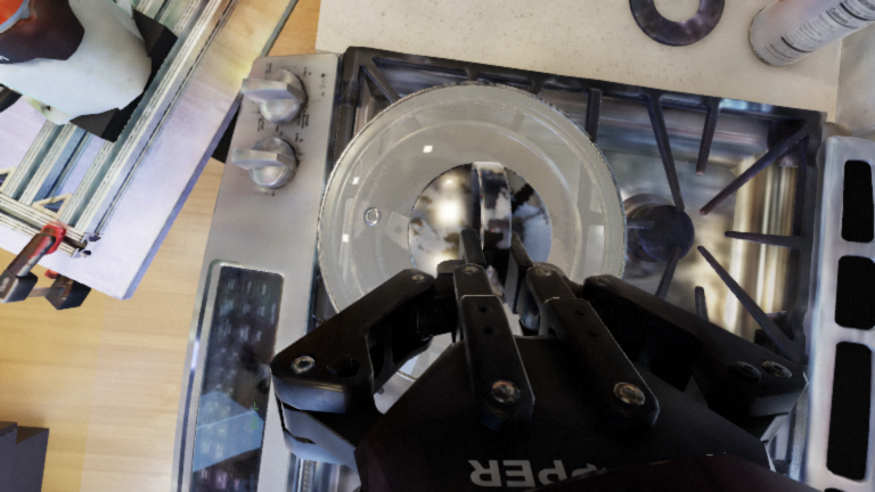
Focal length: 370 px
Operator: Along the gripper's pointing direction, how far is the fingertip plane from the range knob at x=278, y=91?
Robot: 0.233 m
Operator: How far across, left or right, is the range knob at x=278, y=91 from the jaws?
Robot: Left: 0.169 m
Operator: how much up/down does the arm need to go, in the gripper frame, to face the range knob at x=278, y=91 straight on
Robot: Up: 0.060 m
